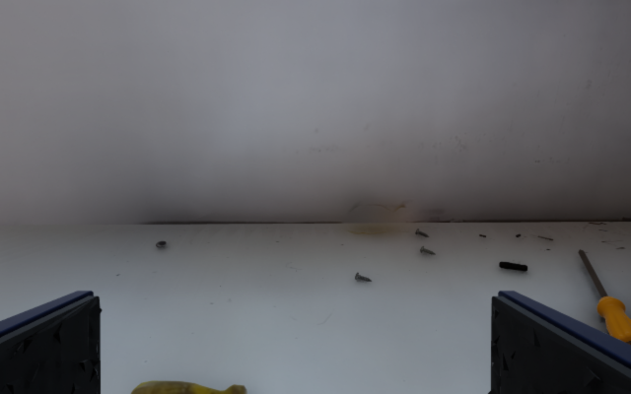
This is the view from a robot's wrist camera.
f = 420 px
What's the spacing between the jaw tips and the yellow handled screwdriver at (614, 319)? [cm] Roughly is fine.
Looks like 30 cm.
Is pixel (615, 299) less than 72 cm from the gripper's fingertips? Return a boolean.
true
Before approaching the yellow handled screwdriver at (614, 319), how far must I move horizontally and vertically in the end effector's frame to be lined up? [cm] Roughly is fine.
You'd move 22 cm right and 6 cm down.
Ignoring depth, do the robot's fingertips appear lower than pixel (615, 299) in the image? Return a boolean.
True.
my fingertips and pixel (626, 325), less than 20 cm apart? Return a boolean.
false
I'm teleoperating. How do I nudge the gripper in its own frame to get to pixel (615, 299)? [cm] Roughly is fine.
The gripper should go 23 cm right, 5 cm down and 22 cm forward.
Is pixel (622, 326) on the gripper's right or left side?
I'm going with right.
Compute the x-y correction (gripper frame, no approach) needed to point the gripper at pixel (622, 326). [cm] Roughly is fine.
Aligning the claw with pixel (622, 326) in the gripper's own frame takes 22 cm right and 6 cm down.
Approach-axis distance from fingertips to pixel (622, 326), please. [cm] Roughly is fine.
Still 19 cm.
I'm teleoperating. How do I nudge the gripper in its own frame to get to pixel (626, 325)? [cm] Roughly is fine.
The hand-frame displacement from the fingertips to pixel (626, 325) is 22 cm right, 6 cm down and 19 cm forward.
